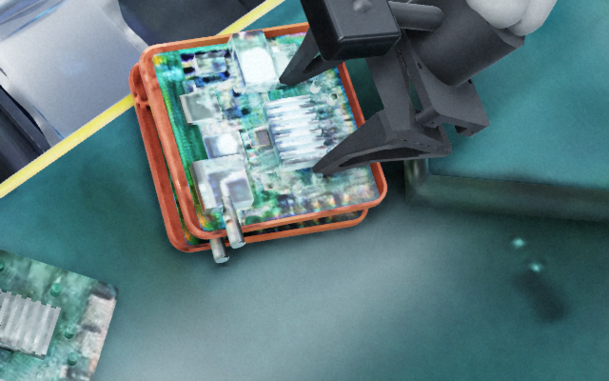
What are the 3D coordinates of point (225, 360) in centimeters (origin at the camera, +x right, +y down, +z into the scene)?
(-4.7, 9.9, 97.5)

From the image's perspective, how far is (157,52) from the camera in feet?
3.338

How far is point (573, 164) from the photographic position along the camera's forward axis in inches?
40.91

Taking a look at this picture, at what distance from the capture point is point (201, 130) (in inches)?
39.41

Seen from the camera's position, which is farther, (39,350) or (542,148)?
(542,148)

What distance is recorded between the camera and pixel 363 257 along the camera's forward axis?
102.7 cm

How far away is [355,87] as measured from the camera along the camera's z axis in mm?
1077

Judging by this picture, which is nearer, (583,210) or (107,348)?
(107,348)

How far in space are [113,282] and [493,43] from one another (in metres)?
0.261

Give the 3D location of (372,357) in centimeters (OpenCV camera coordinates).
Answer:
(4.1, 10.0, 100.0)

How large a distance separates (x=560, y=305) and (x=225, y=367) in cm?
22.3

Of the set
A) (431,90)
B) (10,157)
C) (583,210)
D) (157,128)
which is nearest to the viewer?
(431,90)

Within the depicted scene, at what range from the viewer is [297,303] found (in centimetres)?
100.2

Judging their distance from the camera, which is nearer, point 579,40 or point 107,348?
point 107,348

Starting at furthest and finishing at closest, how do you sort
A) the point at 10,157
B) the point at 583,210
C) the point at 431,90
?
the point at 10,157
the point at 583,210
the point at 431,90

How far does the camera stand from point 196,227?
979 millimetres

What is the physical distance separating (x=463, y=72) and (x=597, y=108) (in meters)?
0.150

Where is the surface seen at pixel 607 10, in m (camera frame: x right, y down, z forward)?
(0.200, -0.119, 1.097)

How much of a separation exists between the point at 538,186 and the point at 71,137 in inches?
11.31

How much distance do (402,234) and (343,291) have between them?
57mm

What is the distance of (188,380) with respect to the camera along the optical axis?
0.964 m

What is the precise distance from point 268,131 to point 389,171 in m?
0.092

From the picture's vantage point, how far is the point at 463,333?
1022 mm
